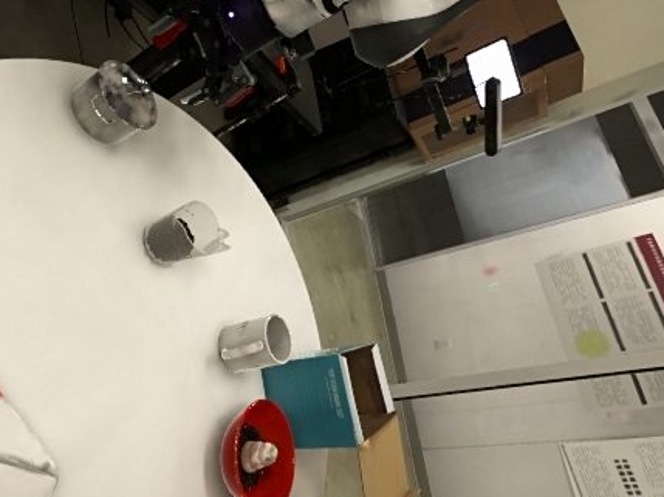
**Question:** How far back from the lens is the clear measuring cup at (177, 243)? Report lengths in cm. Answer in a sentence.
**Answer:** The z-distance from the camera to the clear measuring cup at (177, 243) is 57.3cm.

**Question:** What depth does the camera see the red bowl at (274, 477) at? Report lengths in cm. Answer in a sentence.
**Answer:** Looking through the camera, the red bowl at (274, 477) is about 68.2cm away.

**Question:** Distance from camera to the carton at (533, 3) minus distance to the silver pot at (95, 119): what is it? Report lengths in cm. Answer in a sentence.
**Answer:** Taking the silver pot at (95, 119) as the reference, the carton at (533, 3) is farther away by 133.5cm.

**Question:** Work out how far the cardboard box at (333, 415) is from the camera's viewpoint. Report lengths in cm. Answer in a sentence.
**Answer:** From the lens, the cardboard box at (333, 415) is about 71.8cm away.

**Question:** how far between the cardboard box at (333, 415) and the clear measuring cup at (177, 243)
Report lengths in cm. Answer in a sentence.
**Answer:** The estimated distance from the clear measuring cup at (177, 243) to the cardboard box at (333, 415) is 38.6cm.

